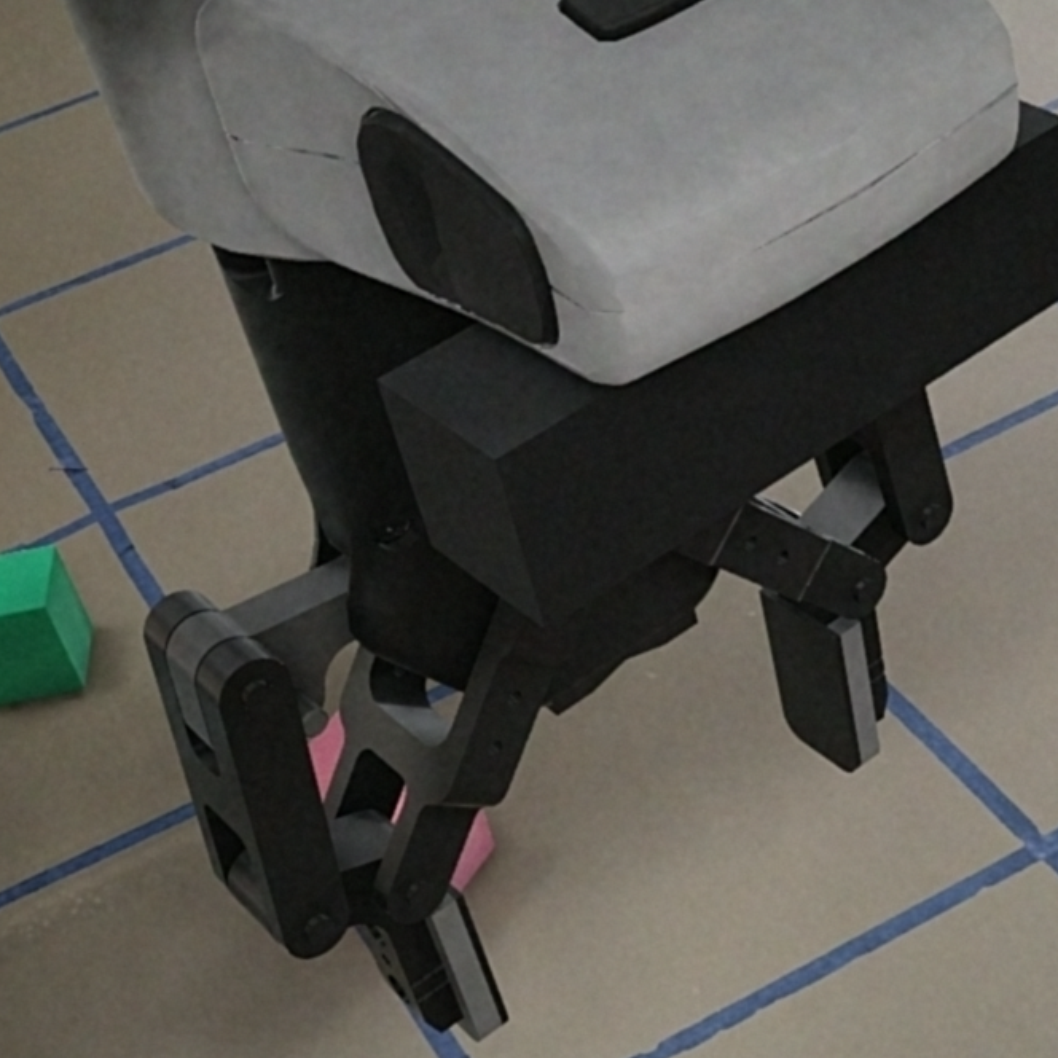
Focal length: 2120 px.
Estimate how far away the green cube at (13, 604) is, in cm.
97.4
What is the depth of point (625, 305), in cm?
22.5
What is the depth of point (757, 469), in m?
0.26
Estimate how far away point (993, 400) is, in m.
1.05
